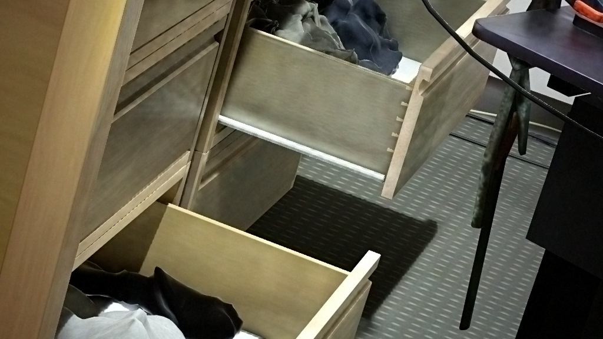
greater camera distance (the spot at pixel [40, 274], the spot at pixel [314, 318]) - The spot at pixel [314, 318]
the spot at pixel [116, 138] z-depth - 2.76 m
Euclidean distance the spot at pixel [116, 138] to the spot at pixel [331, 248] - 1.02 m
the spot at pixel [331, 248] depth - 3.72 m
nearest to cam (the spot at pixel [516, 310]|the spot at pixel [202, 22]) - The spot at pixel [202, 22]
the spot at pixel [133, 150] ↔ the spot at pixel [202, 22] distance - 0.22 m
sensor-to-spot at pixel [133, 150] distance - 2.86 m
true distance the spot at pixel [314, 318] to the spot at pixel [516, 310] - 0.90 m
